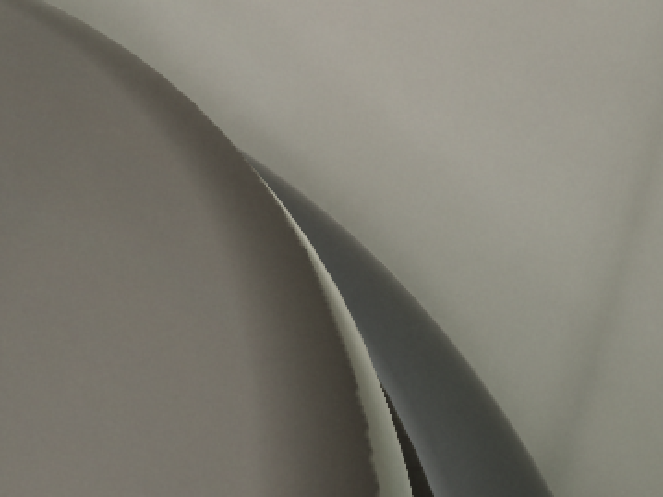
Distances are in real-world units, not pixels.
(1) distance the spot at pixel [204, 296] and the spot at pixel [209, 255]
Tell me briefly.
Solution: Approximately 0.008 meters.
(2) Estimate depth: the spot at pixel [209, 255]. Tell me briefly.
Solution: Maybe 0.124 meters.
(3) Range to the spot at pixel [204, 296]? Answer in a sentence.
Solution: The spot at pixel [204, 296] sits about 0.118 meters away.
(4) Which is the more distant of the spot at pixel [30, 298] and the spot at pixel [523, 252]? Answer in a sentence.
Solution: That's the spot at pixel [523, 252].
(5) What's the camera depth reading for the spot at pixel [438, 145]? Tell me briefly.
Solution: Roughly 0.258 meters.
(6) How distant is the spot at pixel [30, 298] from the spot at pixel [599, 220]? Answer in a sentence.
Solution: The distance is about 0.164 meters.
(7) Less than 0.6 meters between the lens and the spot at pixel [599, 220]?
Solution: yes
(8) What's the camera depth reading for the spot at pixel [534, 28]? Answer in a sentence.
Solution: It's roughly 0.233 meters from the lens.
